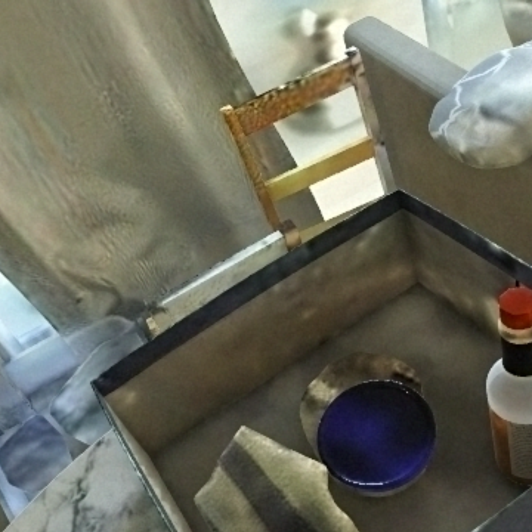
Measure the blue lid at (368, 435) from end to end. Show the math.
True size ≈ 8.6 cm
Opposite edges: (318, 435), (437, 435)
Size in pixels = 437 - 318 = 119 px
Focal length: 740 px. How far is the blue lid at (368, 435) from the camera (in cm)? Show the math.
Distance = focal length · true size / size in pixels = 740 · 8.6 / 119 = 53.5 cm
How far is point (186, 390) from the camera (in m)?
0.649
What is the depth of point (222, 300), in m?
0.614
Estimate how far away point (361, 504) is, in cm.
57.4
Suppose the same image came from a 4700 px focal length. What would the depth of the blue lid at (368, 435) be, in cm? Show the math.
Distance = focal length · true size / size in pixels = 4700 · 8.6 / 119 = 339.7 cm
